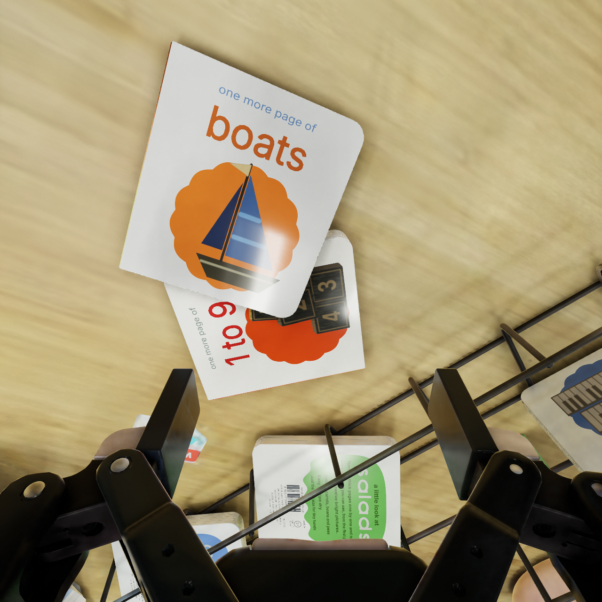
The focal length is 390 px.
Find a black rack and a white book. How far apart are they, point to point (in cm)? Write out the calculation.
Black rack: pixel (412, 438), depth ≈ 22.0 cm
White book: pixel (234, 180), depth ≈ 17.4 cm
Gap across the image ≈ 16.0 cm
Depth gap = 22.0 - 17.4 = 4.6 cm
Distance = √(gap across the image² + depth gap²) = √(16.0² + 4.6²) = 16.6 cm
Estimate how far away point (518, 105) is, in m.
0.19
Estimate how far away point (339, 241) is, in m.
0.20
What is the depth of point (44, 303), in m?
0.21
